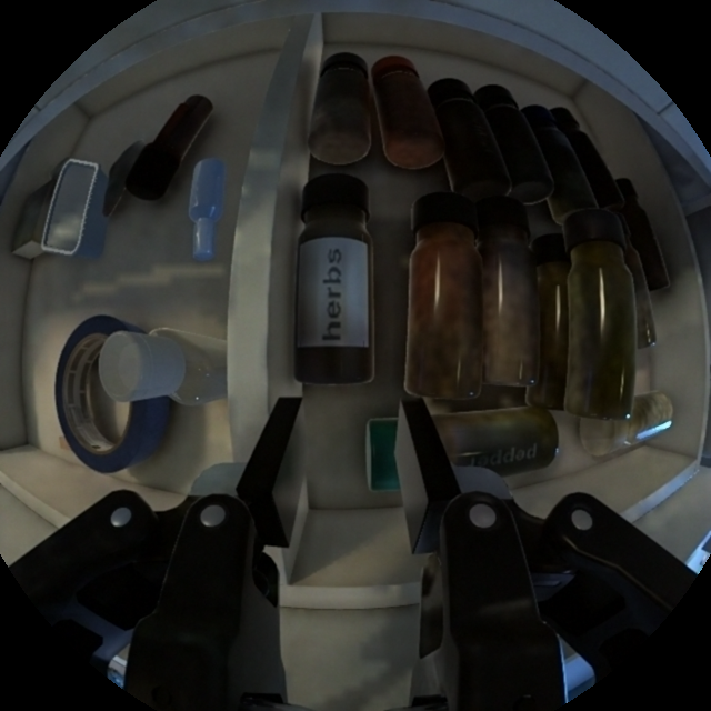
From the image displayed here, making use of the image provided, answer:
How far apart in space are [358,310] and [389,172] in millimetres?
121

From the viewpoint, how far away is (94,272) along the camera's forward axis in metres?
0.162

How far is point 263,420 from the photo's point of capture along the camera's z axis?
0.299 ft

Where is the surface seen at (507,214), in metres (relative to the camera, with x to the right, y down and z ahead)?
(0.087, -0.081, 0.131)

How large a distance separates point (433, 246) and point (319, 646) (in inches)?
7.43

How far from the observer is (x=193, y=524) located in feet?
0.108

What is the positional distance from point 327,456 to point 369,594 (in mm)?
88

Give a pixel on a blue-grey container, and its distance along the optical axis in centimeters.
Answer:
[81, 208], 13.1 centimeters

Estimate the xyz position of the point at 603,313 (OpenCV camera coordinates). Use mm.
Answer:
(119, -20, 97)

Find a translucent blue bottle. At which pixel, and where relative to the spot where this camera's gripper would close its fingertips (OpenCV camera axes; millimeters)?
(203,180), offset (-99, -136, 59)

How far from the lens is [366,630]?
7.6cm

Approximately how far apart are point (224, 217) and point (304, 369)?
13.1 centimetres

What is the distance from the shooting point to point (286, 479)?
0.055 metres

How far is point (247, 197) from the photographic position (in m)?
0.094

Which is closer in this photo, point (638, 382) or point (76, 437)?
point (76, 437)

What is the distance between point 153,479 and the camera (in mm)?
159

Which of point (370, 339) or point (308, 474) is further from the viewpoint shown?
point (308, 474)

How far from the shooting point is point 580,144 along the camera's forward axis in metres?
0.140

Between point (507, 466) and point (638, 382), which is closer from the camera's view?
point (507, 466)
